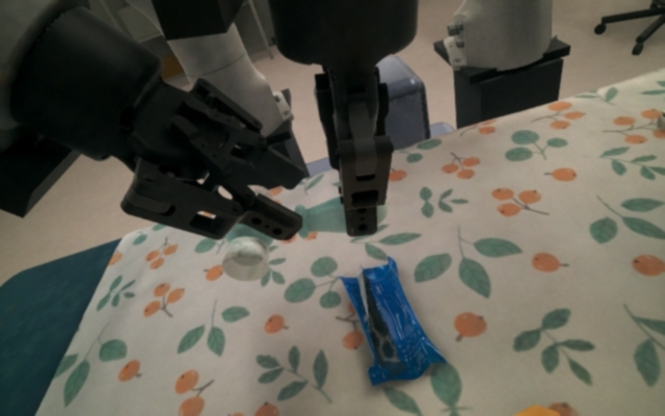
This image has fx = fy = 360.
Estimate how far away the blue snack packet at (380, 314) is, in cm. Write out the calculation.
Real size ≈ 11.0 cm
Endpoints: (358, 267), (411, 379)
Size in the image = √((411 − 358)² + (379 − 267)²) = 124 px
Distance from the camera = focal length × real size / size in the image = 360 × 11.0 / 124 = 31.9 cm
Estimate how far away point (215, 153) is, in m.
0.224
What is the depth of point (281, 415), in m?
0.306
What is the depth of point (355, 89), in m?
0.177
